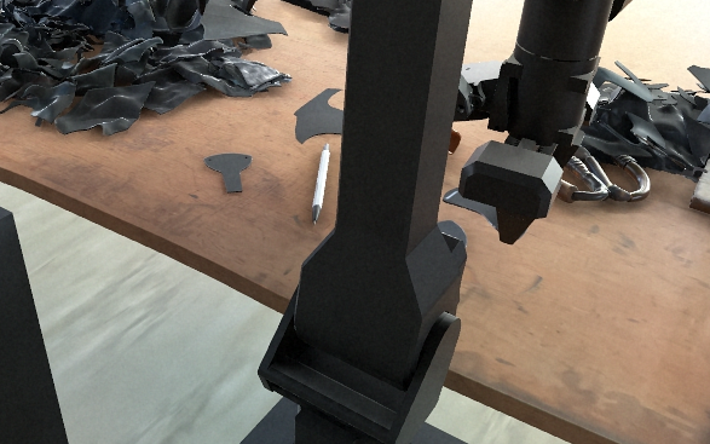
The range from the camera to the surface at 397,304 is 34.4cm.
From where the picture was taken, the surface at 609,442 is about 48.4cm away.
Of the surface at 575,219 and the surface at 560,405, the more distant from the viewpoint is the surface at 575,219.
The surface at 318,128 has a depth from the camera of 80.7cm.
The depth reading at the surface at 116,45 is 94.3cm.
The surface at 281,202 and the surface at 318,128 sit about 15.1cm from each other.
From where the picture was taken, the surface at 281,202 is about 68.5cm away.
